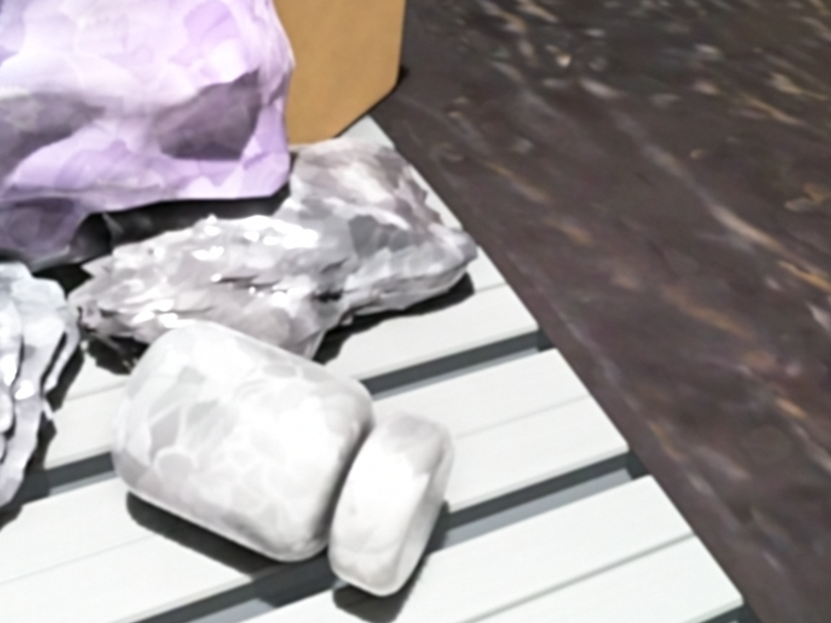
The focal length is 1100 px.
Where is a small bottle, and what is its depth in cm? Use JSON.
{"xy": [231, 457], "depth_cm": 21.2}
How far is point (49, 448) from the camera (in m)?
0.250
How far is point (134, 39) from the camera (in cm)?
24.4
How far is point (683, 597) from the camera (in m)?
0.234
